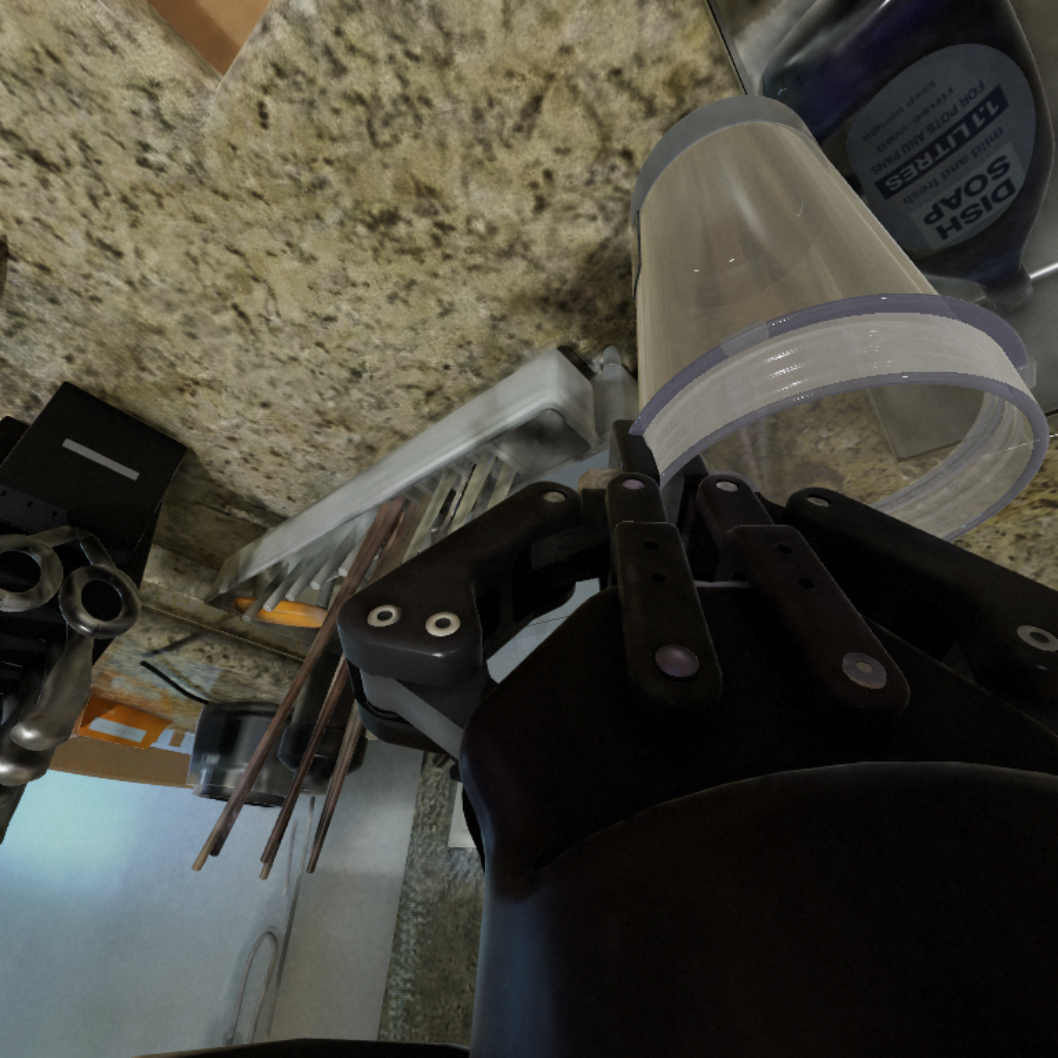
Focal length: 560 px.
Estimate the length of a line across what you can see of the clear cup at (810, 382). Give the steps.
True size ≈ 16.0 cm
Edges: (631, 205), (963, 534)
Size in the image = √((963 - 631)² + (534 - 205)²) = 467 px
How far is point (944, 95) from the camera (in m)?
0.32
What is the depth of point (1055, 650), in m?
0.08
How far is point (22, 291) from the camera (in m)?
0.36
